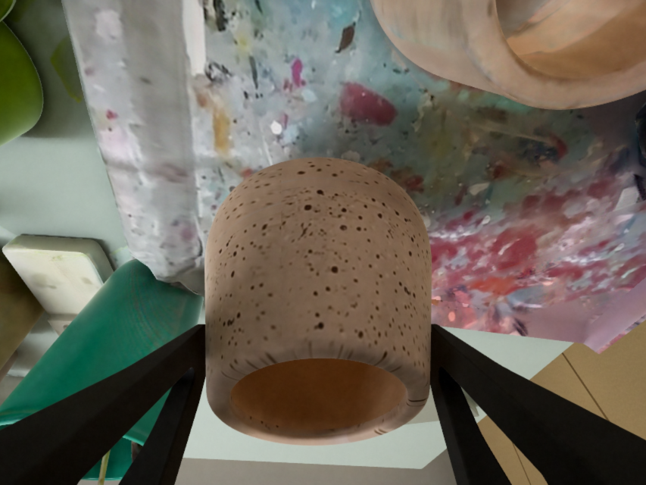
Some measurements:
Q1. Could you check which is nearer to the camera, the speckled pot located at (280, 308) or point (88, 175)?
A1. The speckled pot located at (280, 308).

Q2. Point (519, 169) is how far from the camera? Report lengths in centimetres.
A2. About 19.5 cm.

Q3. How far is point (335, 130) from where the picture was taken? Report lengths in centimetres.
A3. About 17.7 cm.

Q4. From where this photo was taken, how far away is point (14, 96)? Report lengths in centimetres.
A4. About 15.3 cm.

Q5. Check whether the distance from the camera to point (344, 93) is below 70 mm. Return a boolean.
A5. False

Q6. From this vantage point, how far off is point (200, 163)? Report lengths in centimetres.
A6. About 18.3 cm.

